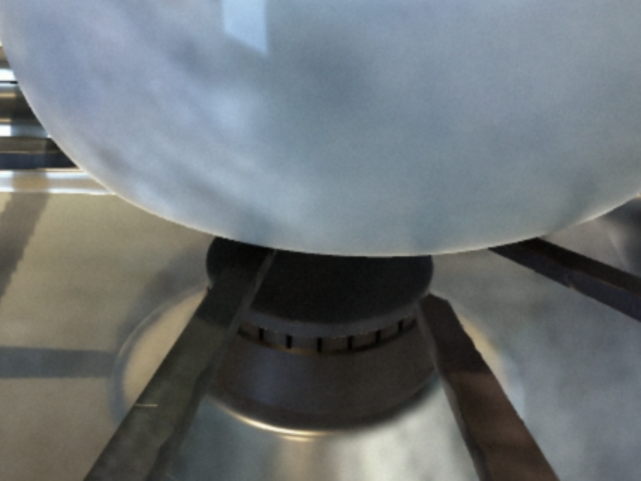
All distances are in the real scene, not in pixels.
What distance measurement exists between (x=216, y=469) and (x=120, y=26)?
125mm

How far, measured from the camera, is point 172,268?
1.057 feet

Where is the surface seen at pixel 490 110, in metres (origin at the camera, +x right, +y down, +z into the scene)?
(0.027, -0.021, 0.151)

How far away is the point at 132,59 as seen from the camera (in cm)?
15.6

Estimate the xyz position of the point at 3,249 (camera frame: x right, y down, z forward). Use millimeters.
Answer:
(-111, 3, 330)

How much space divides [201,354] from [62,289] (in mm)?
154

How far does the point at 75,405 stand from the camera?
0.863 feet

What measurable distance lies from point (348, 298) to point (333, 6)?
0.11 m

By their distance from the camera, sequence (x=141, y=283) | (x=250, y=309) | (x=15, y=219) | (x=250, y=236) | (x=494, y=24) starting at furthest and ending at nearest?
(x=15, y=219), (x=141, y=283), (x=250, y=309), (x=250, y=236), (x=494, y=24)

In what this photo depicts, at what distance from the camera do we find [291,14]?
14.1 centimetres

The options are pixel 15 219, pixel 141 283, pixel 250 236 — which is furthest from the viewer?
pixel 15 219

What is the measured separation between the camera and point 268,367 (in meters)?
0.24

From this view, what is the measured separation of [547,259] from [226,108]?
0.08 metres

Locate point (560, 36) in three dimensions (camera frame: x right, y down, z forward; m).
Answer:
(0.037, -0.031, 0.146)

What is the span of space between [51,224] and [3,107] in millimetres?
59

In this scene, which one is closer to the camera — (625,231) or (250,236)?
(250,236)

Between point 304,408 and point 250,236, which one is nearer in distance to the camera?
point 250,236

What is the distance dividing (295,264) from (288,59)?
0.11 meters

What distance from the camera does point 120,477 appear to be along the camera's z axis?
14.4 cm

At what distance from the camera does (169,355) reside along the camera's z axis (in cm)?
16.9

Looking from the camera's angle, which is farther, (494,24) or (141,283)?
(141,283)

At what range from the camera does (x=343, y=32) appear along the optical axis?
5.58 inches

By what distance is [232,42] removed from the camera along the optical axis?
146 mm
